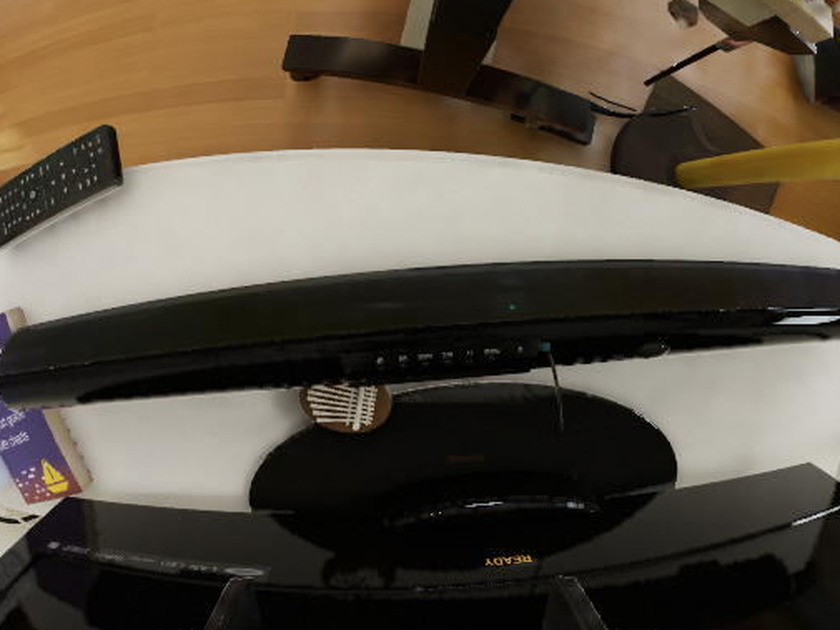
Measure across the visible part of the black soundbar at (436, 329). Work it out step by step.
Physical size ≈ 7.4 cm
Endpoints: (431, 266), (440, 380)
Size in the image = √((440 − 431)² + (380 − 266)²) = 114 px
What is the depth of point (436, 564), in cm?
27.5
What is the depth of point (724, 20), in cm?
24.9
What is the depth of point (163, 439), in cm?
36.3
